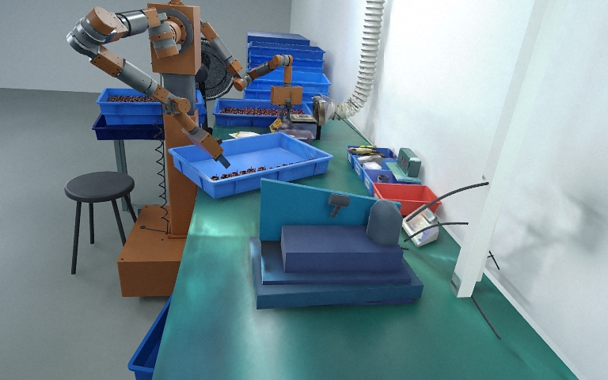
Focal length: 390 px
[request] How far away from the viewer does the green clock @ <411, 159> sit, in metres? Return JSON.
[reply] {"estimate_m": 1.50}
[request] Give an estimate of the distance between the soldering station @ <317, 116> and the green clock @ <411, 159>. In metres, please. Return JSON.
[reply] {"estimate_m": 0.72}
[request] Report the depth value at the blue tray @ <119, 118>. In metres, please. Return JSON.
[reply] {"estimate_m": 2.20}
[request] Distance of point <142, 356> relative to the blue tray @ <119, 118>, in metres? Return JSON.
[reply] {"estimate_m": 1.41}
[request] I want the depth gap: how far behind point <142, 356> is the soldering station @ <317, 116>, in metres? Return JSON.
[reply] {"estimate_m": 0.77}
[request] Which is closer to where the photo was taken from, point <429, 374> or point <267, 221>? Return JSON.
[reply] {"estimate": "point <429, 374>"}
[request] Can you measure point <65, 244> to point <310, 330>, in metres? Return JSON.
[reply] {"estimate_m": 2.05}
